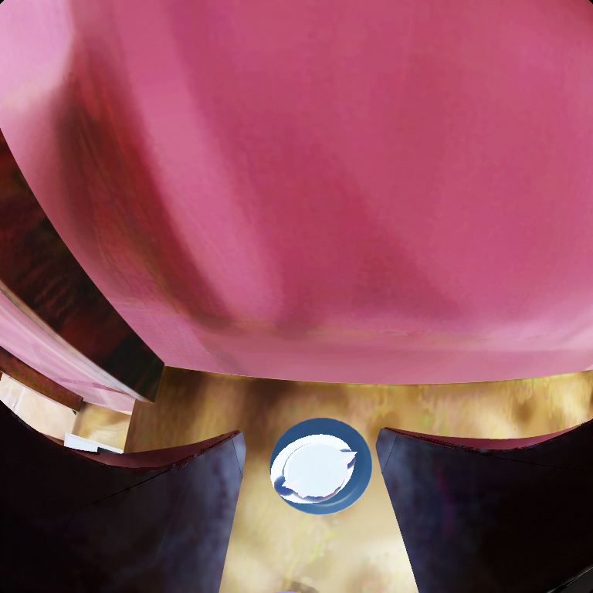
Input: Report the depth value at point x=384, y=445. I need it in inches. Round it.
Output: 4 in.
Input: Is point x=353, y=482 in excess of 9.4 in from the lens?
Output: Nope.
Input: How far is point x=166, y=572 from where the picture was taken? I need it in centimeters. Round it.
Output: 3 cm.
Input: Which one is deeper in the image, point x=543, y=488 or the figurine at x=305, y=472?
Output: The figurine at x=305, y=472.
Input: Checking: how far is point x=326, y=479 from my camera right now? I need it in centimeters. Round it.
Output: 7 cm.
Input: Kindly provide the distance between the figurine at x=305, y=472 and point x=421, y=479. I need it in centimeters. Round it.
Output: 3 cm.
